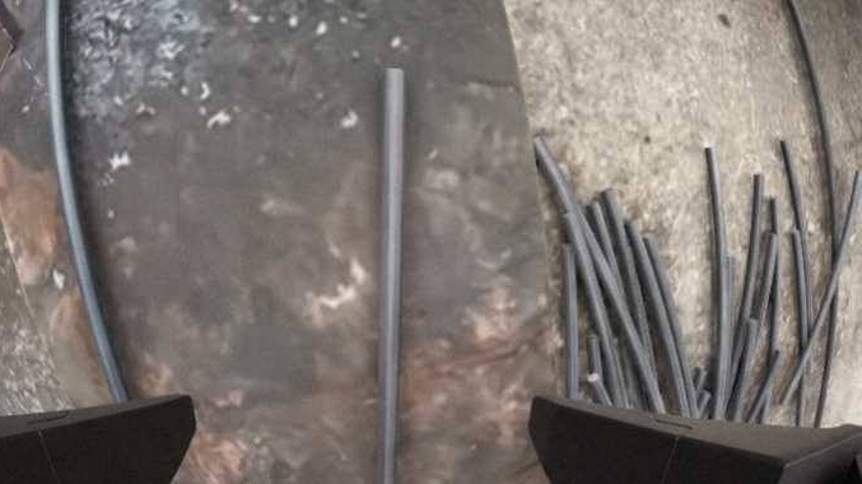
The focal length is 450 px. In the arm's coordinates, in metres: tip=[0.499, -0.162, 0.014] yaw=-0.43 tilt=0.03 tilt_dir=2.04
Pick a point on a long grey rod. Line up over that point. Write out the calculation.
Long grey rod: pixel (805, 49)
Going straight down, the gripper lands at: (363, 383)
Gap right in the picture ≈ 0.240 m
Gap up in the picture ≈ 0.152 m
Picture right, in the arm's axes = (cos(yaw), sin(yaw)) = (cos(-0.43), sin(-0.43)) = (0.909, -0.417)
Picture up, in the arm's axes = (-sin(yaw), cos(yaw)) = (0.417, 0.909)
Move = gap right × picture right + gap up × picture up = 0.240 × (0.909, -0.417) + 0.152 × (0.417, 0.909) = (0.282, 0.038) m
New position = tip + move = (0.499, -0.162) + (0.282, 0.038) = (0.781, -0.124) m
Distance to move = √(0.282² + 0.038²) = 0.285 m
Lined up before moving (within 0.02 m)? 0.285 ≥ 0.02, so no
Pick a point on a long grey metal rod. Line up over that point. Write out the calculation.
Long grey metal rod: pixel (51, 56)
Going straight down, the gripper lands at: (363, 383)
Gap right in the picture ≈ -0.089 m
Gap up in the picture ≈ 0.097 m
Picture right, in the arm's axes = (cos(yaw), sin(yaw)) = (cos(-0.43), sin(-0.43)) = (0.909, -0.417)
Picture up, in the arm's axes = (-sin(yaw), cos(yaw)) = (0.417, 0.909)
Move = gap right × picture right + gap up × picture up = -0.089 × (0.909, -0.417) + 0.097 × (0.417, 0.909) = (-0.040, 0.125) m
New position = tip + move = (0.499, -0.162) + (-0.040, 0.125) = (0.459, -0.037) m
Distance to move = √((-0.040)² + 0.125²) = 0.131 m
Lined up before moving (within 0.02 m)? 0.131 ≥ 0.02, so no
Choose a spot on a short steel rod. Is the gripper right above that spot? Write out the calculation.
Short steel rod: pixel (804, 336)
Going straight down, the gripper lands at: (363, 383)
Gap right in the picture ≈ 0.259 m
Gap up in the picture ≈ -0.015 m, ignoring height (the point only appears above the landing spot because of the viewpoint)
Picture right, in the arm's axes = (cos(yaw), sin(yaw)) = (cos(-0.43), sin(-0.43)) = (0.909, -0.417)
Picture up, in the arm's axes = (-sin(yaw), cos(yaw)) = (0.417, 0.909)
Move = gap right × picture right + gap up × picture up = 0.259 × (0.909, -0.417) + (-0.015) × (0.417, 0.909) = (0.229, -0.122) m
New position = tip + move = (0.499, -0.162) + (0.229, -0.122) = (0.728, -0.284) m
Distance to move = √(0.229² + (-0.122)²) = 0.259 m
Lined up (within 0.02 m)? 0.259 ≥ 0.02, so no
